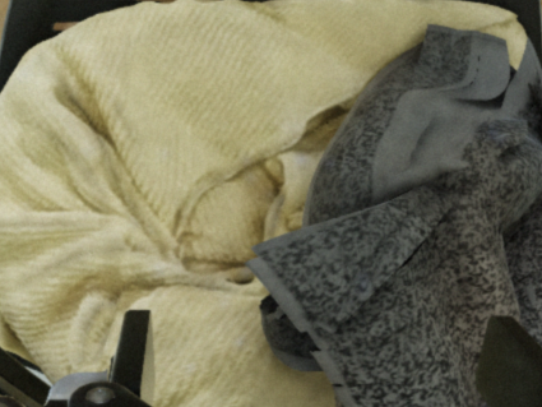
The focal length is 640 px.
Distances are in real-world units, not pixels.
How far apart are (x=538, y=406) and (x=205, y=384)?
0.251 meters

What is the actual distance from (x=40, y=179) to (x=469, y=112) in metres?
0.268

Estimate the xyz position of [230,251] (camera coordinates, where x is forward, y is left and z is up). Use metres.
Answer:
(0.402, 0.026, -0.031)

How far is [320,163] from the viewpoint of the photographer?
379 mm

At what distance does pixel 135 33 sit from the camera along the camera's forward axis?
40.3 cm

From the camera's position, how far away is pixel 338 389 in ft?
0.942

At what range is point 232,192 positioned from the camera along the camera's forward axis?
421 mm

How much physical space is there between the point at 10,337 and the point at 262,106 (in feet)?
0.772

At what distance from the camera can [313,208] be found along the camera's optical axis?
1.188 ft

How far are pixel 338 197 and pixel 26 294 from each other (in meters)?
0.207

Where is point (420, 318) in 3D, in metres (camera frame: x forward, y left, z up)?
(0.293, -0.071, -0.053)

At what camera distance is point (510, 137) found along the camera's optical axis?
33.3 centimetres

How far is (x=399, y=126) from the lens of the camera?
13.71 inches

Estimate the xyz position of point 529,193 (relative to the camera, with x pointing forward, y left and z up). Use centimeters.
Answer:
(34.8, -14.9, 0.9)

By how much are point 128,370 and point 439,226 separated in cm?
23.2

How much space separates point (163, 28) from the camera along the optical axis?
40.8cm

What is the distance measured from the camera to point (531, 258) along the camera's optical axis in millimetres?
380

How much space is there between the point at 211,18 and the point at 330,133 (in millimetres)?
112
